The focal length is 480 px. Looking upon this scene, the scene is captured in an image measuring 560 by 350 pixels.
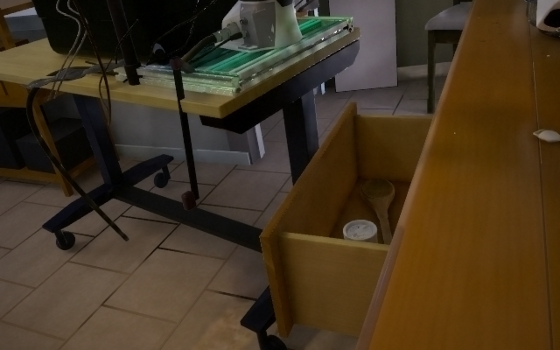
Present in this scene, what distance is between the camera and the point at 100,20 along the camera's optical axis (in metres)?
1.259

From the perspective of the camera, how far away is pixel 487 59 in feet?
1.871

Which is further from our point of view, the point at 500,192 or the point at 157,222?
the point at 157,222

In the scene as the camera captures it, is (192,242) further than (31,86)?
Yes

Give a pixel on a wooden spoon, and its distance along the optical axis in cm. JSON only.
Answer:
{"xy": [376, 198], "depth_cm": 77.6}

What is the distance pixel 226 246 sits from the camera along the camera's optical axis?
5.881ft

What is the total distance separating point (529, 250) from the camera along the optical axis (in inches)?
10.85

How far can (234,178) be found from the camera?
7.390ft

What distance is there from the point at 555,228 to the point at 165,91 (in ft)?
2.974

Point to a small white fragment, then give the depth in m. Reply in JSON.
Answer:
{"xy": [550, 137], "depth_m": 0.379}

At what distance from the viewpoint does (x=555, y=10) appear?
1.457 ft

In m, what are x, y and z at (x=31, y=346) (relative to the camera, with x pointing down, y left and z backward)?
(0.527, 0.764, -1.485)

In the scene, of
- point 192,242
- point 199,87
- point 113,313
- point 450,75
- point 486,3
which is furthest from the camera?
point 192,242

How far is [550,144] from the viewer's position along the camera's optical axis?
377mm

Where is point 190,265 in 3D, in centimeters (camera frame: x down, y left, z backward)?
(32.3, 32.0, -172.2)

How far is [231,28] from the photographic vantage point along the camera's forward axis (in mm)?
1125

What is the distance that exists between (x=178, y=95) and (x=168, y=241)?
100.2cm

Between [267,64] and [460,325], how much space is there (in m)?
0.872

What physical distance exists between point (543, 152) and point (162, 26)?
0.998 meters
